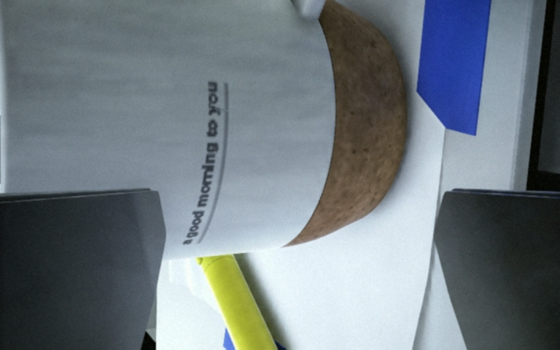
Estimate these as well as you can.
the point at (550, 230) z distance from camera (m)	0.065
the point at (539, 52) distance from viewpoint (m)	0.150
camera range to the yellow highlighter at pixel (245, 307) (m)	0.262
